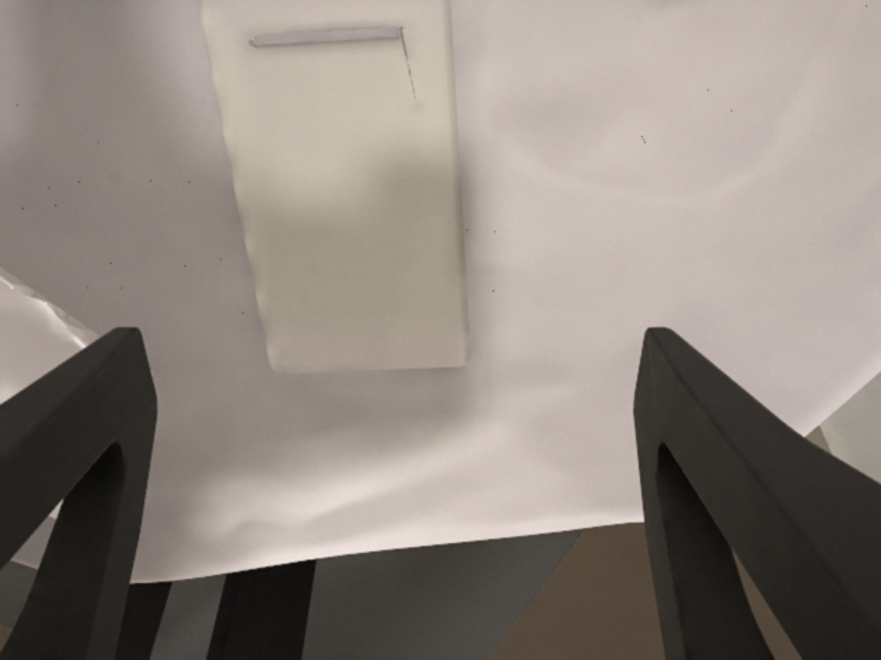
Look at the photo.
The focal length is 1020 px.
[INFO] fingertip-to-flat off-white rectangle distance (centimetres): 7
[INFO] the surface at (344, 220) distance to camera (centimetres): 20
[INFO] fingertip-to-surface at (459, 289) distance (centimetres): 8
[INFO] the surface at (311, 43) horizontal side vs hand: left
[INFO] sensor-to-surface at (311, 43) distance (centimetres): 18
